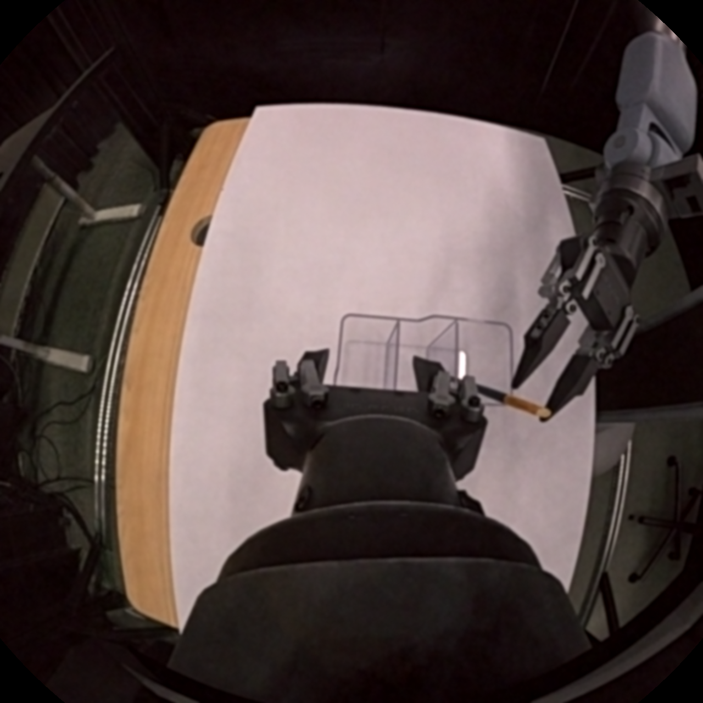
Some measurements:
Question: Need the closer of the brush near (528, 407) and the spot at pixel (311, 29) to the camera.
Answer: It looks like the brush near (528, 407) is nearer.

Question: The spot at pixel (199, 224) to the brush near (528, 407), how far? Give it in metres.
Answer: About 0.436 m.

Question: Calculate the distance from the spot at pixel (311, 29) to the spot at pixel (319, 433). Give it in metres.
Answer: About 1.457 m.

Question: Check if the spot at pixel (598, 180) is closer to camera than the spot at pixel (578, 382).
Answer: nope

